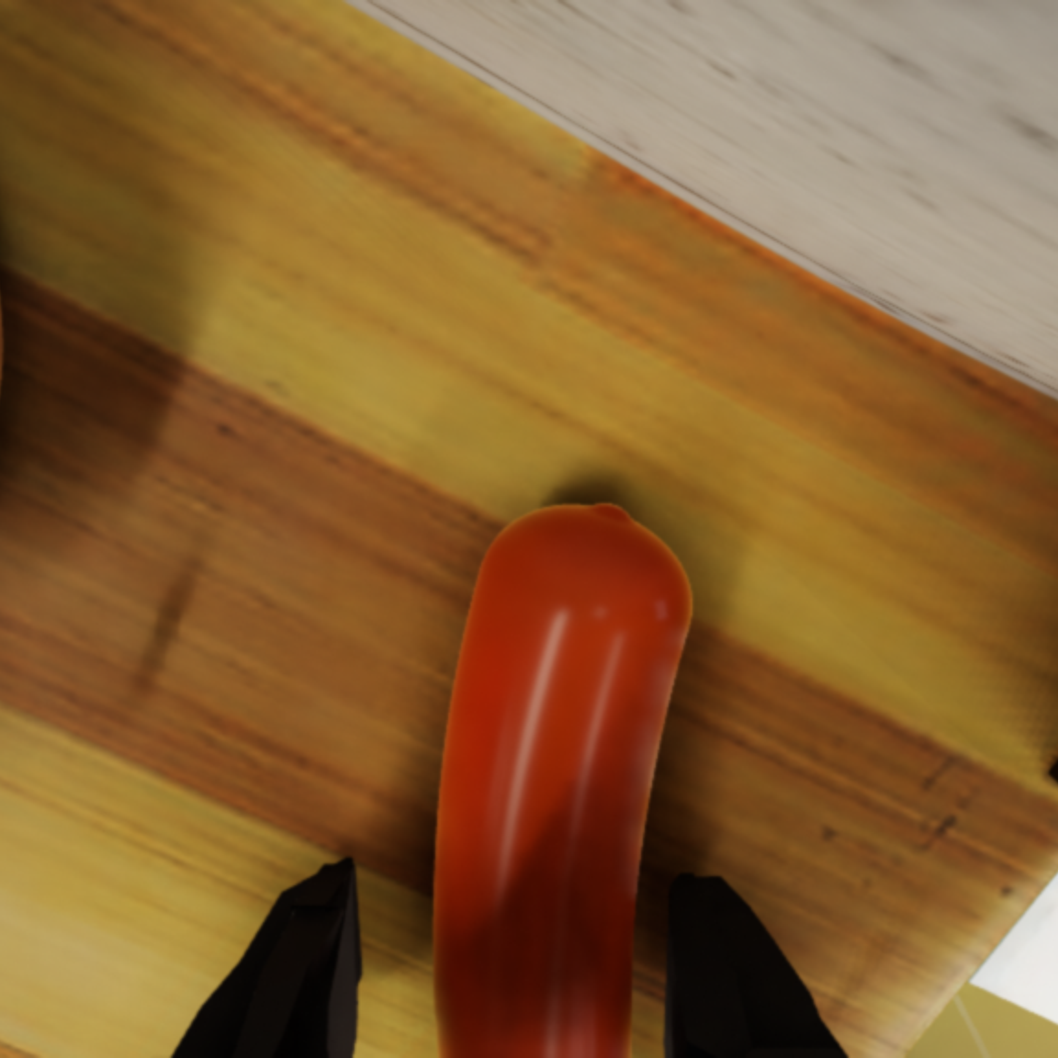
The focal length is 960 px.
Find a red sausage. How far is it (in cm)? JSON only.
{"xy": [540, 831], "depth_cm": 11.3}
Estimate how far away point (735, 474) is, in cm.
12.9
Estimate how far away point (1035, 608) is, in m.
0.13
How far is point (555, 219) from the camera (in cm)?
12.0
